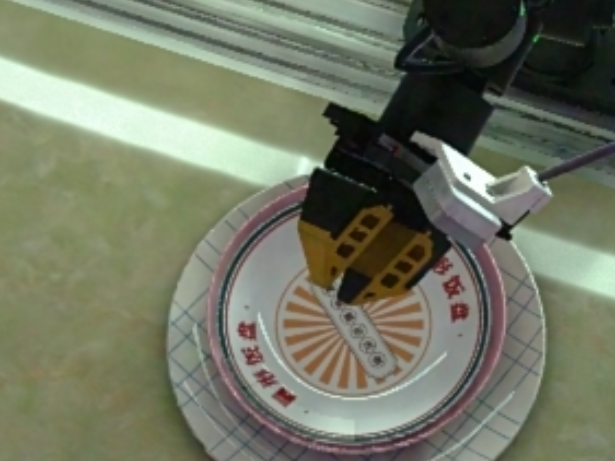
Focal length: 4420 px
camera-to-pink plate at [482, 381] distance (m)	2.89
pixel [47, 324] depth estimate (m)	2.95
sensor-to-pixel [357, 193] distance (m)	2.56
